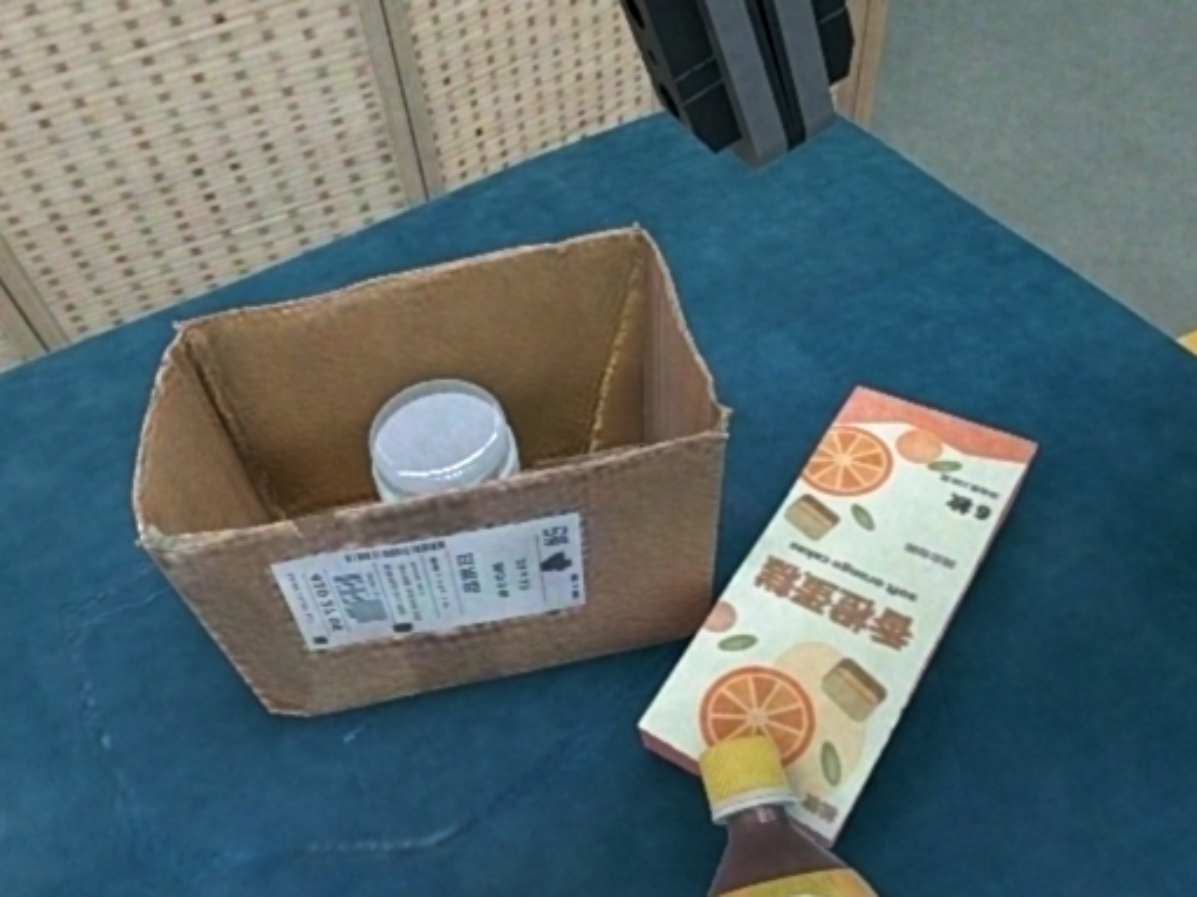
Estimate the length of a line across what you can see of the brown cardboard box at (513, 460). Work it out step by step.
Actual span ≈ 23.9 cm
Edge pixels: (136, 541), (732, 414)
Span in the image = sqrt((732 - 136)^2 + (541 - 414)^2) = 609 px
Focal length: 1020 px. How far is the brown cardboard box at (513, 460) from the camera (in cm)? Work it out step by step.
Depth = focal length * actual span / span in the image = 1020 * 23.9 / 609 = 40.0 cm
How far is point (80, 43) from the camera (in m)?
1.014
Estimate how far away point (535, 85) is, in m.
1.248
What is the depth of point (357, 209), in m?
1.239
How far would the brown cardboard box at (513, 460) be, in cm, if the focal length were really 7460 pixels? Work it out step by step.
Depth = focal length * actual span / span in the image = 7460 * 23.9 / 609 = 292.8 cm
